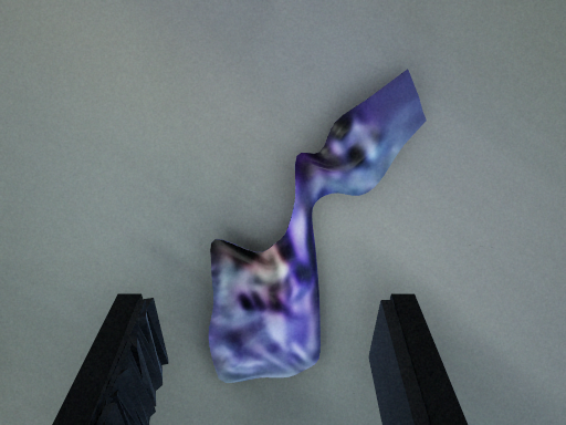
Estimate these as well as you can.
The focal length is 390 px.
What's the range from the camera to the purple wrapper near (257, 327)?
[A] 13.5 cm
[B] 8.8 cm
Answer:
[A] 13.5 cm
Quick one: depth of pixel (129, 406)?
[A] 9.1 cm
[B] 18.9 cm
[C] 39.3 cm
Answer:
[A] 9.1 cm
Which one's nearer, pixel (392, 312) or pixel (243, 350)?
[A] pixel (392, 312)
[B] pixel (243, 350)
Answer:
[A] pixel (392, 312)
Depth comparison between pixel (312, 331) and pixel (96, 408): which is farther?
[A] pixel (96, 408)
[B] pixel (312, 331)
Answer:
[B] pixel (312, 331)
